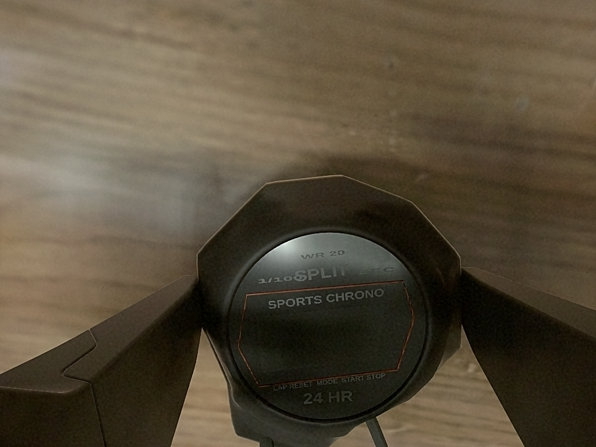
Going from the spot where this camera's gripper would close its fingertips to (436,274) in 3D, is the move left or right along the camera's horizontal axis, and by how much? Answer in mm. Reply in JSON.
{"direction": "right", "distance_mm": 26}

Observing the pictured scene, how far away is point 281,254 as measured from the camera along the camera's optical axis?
9.6cm

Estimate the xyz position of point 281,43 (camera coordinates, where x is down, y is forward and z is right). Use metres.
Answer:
(-0.057, 0.137, -0.005)

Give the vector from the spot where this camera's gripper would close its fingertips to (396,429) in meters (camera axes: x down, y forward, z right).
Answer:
(0.060, 0.052, 0.031)

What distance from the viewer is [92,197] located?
0.470 ft

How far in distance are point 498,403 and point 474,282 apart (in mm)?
91

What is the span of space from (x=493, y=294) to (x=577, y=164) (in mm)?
86

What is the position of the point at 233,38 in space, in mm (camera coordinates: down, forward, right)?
(-58, 136, -20)

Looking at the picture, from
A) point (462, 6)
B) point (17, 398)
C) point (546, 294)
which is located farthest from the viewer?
point (462, 6)

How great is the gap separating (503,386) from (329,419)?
4.0cm

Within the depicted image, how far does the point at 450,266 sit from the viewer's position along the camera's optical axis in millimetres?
102

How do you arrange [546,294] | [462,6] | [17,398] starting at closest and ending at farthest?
[17,398] < [546,294] < [462,6]

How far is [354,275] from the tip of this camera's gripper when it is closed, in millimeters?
16

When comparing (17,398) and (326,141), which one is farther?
(326,141)

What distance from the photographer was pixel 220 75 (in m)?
0.14

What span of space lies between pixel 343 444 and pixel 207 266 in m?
0.10

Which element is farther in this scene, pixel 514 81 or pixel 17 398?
pixel 514 81

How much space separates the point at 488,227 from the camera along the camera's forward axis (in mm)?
150

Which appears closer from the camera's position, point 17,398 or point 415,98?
point 17,398

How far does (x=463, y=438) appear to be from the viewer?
16.4 centimetres

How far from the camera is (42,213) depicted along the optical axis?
0.14m

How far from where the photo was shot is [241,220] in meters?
0.10

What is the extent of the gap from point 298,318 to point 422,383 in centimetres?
3.4

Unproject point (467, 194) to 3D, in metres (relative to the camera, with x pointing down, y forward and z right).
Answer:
(-0.010, 0.147, 0.058)

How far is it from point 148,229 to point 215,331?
61mm

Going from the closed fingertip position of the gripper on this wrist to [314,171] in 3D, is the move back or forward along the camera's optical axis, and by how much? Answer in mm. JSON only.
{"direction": "forward", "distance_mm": 34}

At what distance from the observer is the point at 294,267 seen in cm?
9.7
